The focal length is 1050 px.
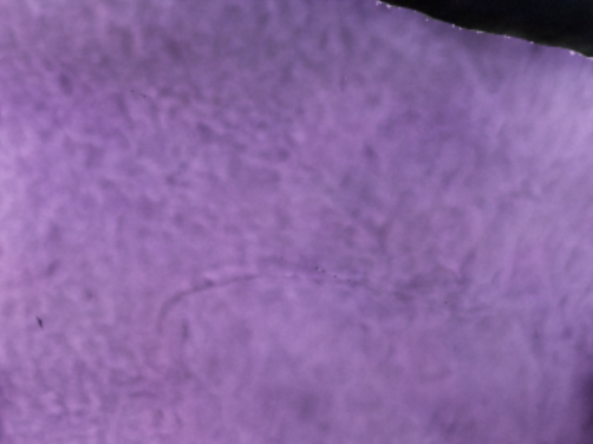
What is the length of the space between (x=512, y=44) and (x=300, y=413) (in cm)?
3.7

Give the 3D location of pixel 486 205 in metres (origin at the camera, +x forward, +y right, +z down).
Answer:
(0.087, 0.016, -0.001)

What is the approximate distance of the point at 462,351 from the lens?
9.2 cm

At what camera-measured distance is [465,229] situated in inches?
3.47

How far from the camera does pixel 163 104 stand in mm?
80

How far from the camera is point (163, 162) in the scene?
83mm

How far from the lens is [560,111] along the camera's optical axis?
8.1 cm

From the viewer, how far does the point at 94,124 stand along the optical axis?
0.08 metres

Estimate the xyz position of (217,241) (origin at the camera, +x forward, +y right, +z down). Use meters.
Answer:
(0.086, -0.006, 0.002)

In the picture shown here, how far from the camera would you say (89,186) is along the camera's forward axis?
0.08 metres

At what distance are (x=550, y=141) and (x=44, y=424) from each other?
0.164 feet

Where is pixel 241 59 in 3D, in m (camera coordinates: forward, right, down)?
(0.077, -0.004, -0.012)

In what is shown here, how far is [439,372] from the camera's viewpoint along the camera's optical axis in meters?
0.09

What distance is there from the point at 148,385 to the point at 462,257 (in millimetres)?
29

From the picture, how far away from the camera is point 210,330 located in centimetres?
8.9

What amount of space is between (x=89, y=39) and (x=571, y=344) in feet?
0.17

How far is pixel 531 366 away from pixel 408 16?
36 millimetres
